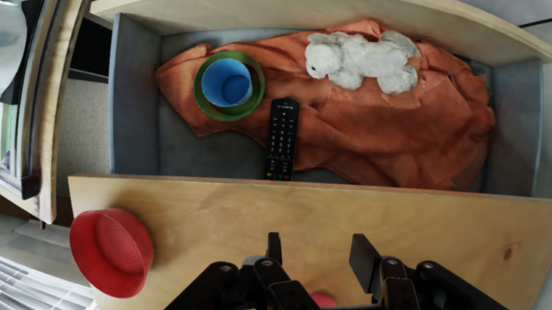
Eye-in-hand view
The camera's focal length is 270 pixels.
- For a student exercise: find the displacement, in the gripper frame, from the fingertips to the red bowl at pixel [108, 250].
a) right: 255 millimeters, then up: 88 millimeters, then forward: 139 millimeters
b) left: 255 millimeters, then up: 88 millimeters, then forward: 139 millimeters
c) right: 255 millimeters, then down: 88 millimeters, then forward: 139 millimeters
d) left: 255 millimeters, then down: 88 millimeters, then forward: 139 millimeters
- d)
- distance from fingertips to the black remote control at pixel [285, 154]?
a) 655 millimeters
b) 313 millimeters
- b)
- Sideways and up-down adjustment to point the claw at the blue cup at pixel [226, 79]?
a) left: 108 millimeters, then up: 159 millimeters
b) right: 108 millimeters, then down: 159 millimeters
c) left: 108 millimeters, then down: 159 millimeters
d) right: 108 millimeters, then up: 159 millimeters
- a)
- lateral delta fingertips to the white plush toy
a) right: 101 millimeters
b) left: 101 millimeters
- a)
- Right or left: which way to slide the gripper toward the point at [146, 256]?
a) left
b) right
- a)
- The point at [314, 139] or the point at [174, 106]: which one is nearer the fingertips?
a) the point at [314, 139]
b) the point at [174, 106]
- a)
